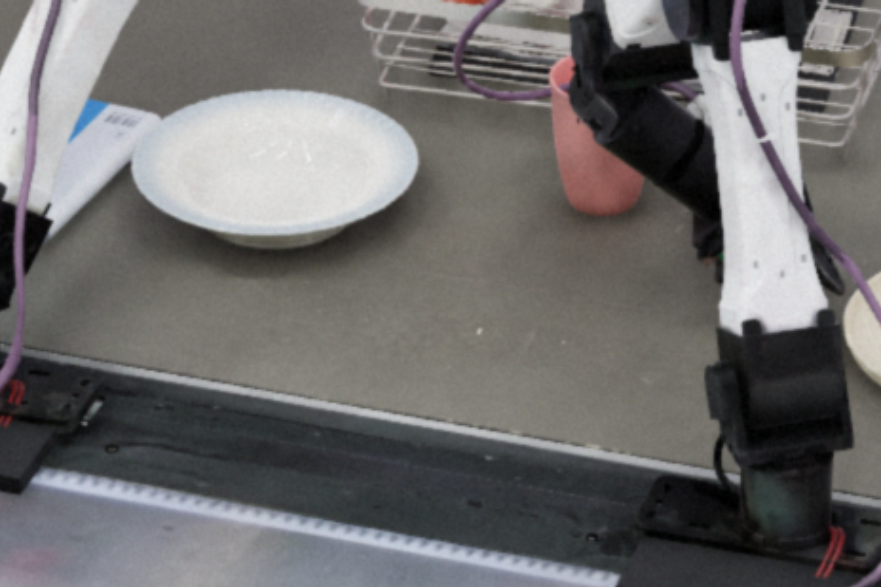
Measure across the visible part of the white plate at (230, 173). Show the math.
Physical size ≈ 21.1 cm
Edge pixels: (131, 169), (417, 169)
Apparent size = 417 − 131 = 286 px
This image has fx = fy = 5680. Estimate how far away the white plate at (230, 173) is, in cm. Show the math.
Depth = focal length × physical size / apparent size = 5680 × 21.1 / 286 = 419.0 cm
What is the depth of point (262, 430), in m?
3.99
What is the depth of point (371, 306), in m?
4.13
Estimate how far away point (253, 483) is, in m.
3.93
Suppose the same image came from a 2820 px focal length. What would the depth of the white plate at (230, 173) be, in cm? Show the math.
Depth = focal length × physical size / apparent size = 2820 × 21.1 / 286 = 208.0 cm
